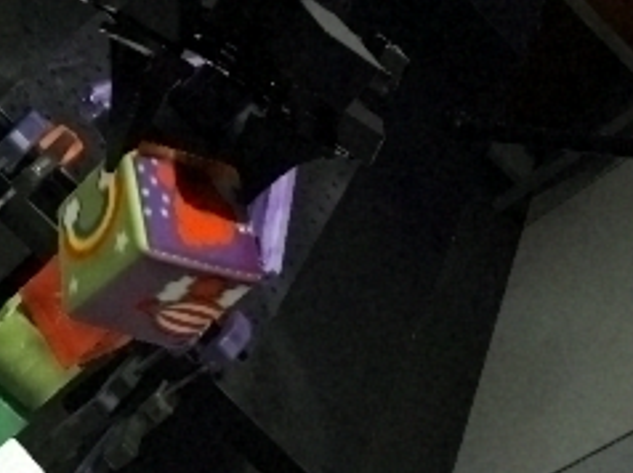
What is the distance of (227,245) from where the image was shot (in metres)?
0.696

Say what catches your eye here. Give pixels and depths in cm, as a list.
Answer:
- large colorful cube (171, 248): 66.8 cm
- yellow-green block (11, 352): 77.9 cm

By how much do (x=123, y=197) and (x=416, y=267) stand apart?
2.592 ft

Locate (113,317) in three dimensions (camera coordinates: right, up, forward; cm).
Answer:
(-10.6, -4.2, 69.9)

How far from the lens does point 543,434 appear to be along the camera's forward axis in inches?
101.84

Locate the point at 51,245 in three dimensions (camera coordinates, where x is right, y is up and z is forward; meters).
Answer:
(-0.218, -0.008, 1.102)

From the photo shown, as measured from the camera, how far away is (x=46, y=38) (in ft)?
3.977

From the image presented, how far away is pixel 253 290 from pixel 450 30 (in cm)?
63.8

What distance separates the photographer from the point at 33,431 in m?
2.065

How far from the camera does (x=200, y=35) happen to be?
68.7cm

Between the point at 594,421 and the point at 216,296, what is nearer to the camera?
the point at 216,296

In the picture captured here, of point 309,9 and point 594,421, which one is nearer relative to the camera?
point 309,9

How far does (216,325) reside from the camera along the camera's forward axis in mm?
1152

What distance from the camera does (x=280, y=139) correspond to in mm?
744

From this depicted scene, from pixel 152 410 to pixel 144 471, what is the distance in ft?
3.585

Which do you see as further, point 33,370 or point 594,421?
point 594,421

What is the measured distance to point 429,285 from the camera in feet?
4.733

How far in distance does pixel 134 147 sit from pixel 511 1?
1.171 m
